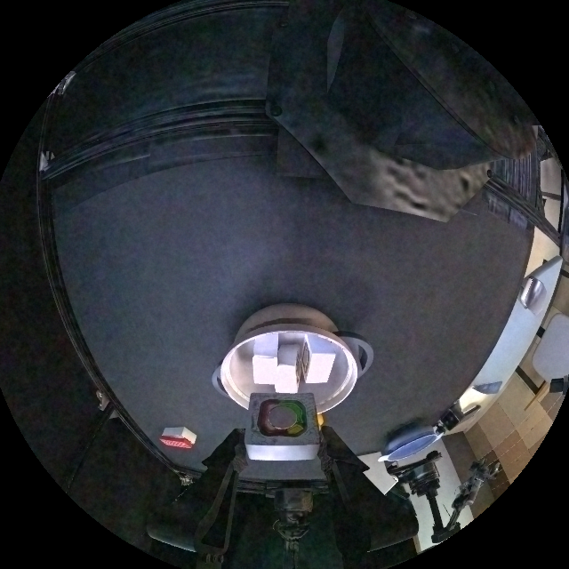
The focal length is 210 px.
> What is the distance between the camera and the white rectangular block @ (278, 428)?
9.1 centimetres
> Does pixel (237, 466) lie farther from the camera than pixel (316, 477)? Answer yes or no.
No
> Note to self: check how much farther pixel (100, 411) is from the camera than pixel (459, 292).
5.1 centimetres
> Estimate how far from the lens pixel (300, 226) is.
16.9 centimetres
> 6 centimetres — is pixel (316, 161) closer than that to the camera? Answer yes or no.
No
